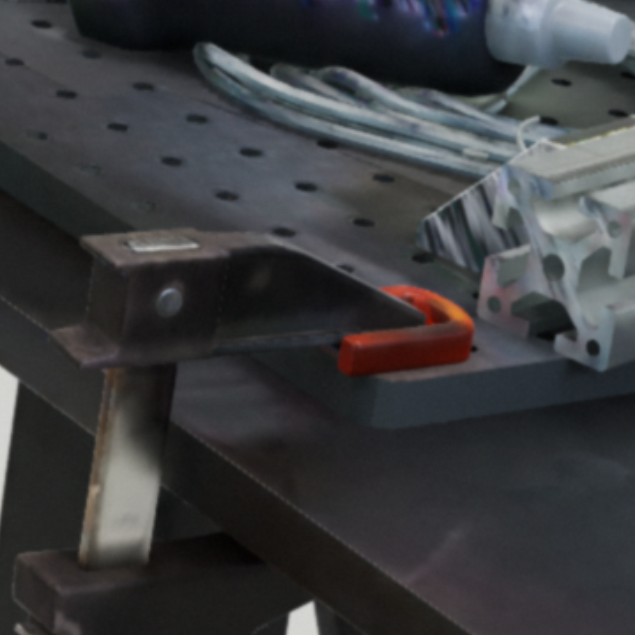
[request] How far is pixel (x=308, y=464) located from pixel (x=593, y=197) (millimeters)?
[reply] 99 millimetres.
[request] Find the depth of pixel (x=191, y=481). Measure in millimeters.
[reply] 1115 millimetres.
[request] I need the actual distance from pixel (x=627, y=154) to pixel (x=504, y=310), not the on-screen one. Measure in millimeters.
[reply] 49 millimetres.
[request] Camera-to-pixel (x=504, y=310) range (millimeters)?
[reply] 1167 millimetres.
